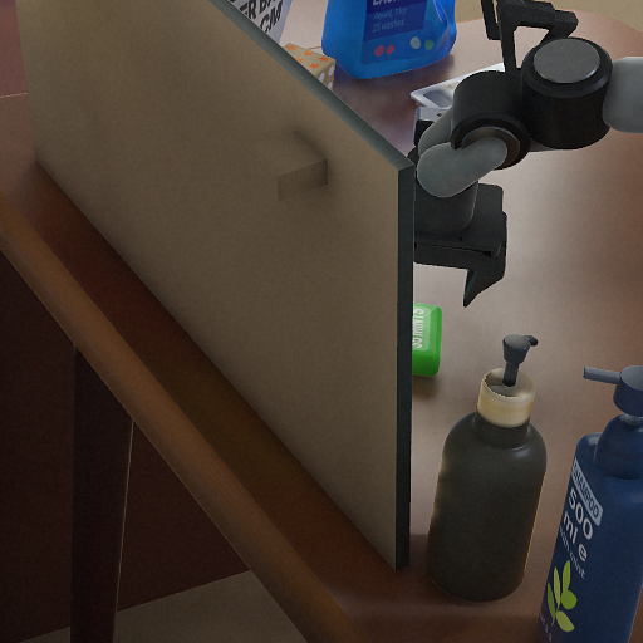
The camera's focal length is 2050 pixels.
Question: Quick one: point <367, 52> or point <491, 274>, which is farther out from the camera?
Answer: point <367, 52>

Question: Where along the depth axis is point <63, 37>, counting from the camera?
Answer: 1.68 m

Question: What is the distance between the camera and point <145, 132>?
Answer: 1.59 m

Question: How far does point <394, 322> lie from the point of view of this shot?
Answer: 1.31 m

